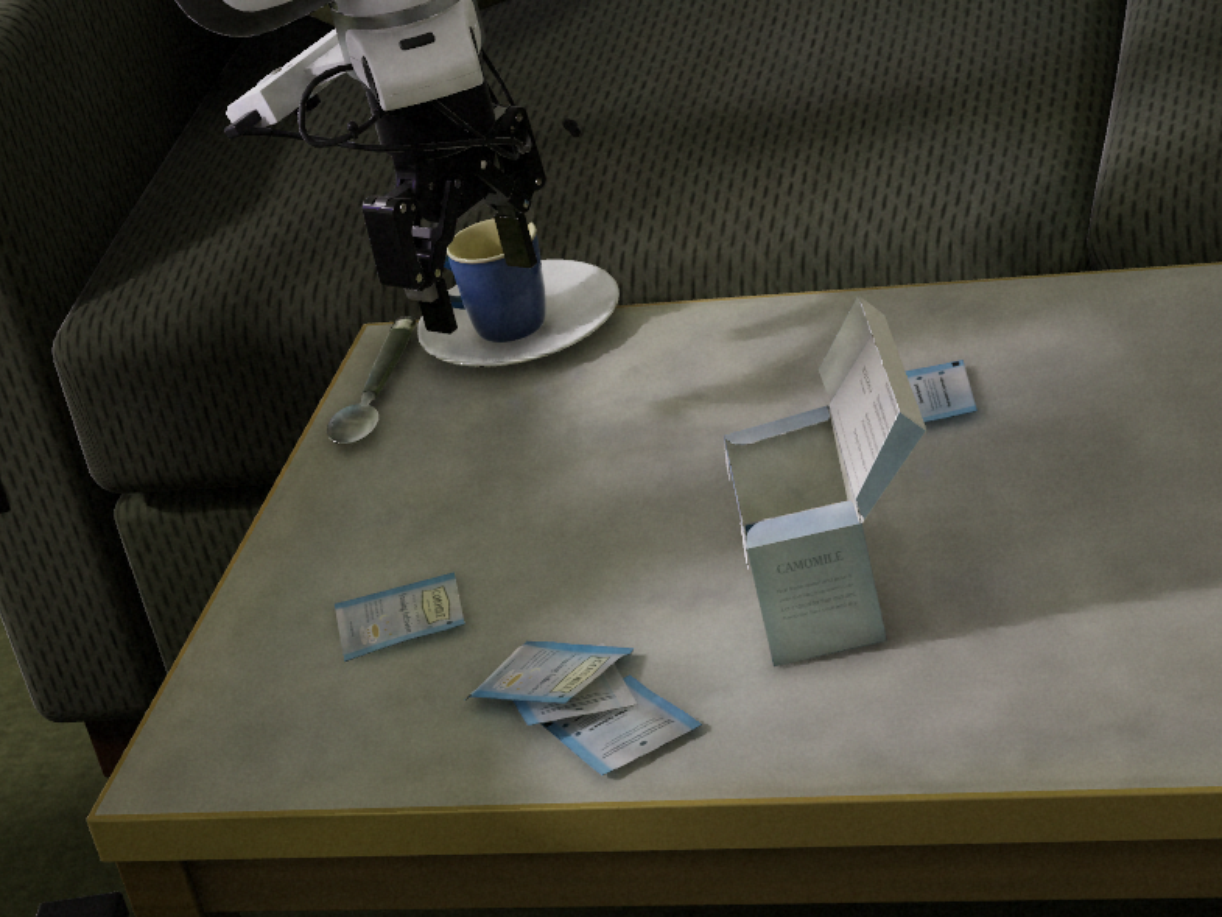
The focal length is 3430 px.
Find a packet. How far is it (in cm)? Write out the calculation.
Location: (413, 618)
Endpoints: (339, 632), (459, 601)
Span in the image = √((459 − 339)² + (632 − 601)²) = 124 px
Actual span ≈ 7.5 cm
Depth = focal length × actual span / span in the image = 3430 × 7.5 / 124 = 207.5 cm
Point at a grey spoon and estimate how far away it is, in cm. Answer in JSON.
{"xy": [352, 419], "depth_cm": 229.0}
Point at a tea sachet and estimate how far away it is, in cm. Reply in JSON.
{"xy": [537, 682], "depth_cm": 196.9}
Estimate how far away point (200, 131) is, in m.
2.785
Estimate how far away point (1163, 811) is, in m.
1.779
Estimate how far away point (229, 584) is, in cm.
215.4
